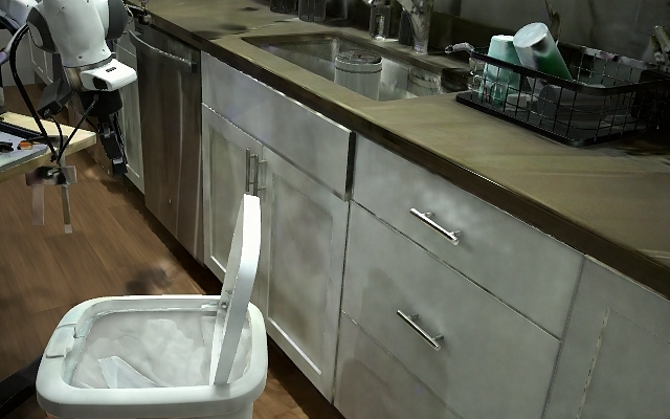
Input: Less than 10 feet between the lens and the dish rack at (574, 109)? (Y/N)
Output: Y
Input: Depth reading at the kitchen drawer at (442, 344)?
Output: 4.3 feet
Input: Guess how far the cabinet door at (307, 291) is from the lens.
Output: 5.8 feet
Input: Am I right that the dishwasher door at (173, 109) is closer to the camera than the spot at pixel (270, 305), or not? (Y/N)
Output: N
